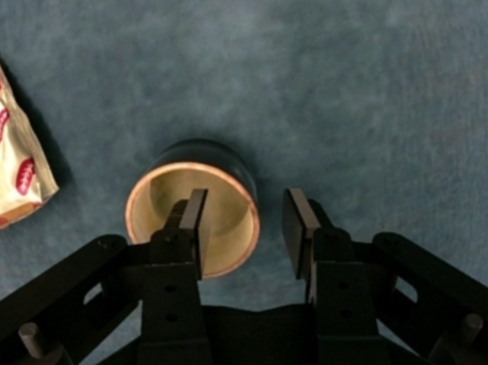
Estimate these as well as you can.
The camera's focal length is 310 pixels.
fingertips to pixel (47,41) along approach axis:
1.3 inches
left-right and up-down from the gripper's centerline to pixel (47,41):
Left 4.2 inches; up 3.2 inches
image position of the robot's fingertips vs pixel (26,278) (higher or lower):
Higher
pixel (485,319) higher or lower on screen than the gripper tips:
Lower
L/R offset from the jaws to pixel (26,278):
Left 6.5 inches
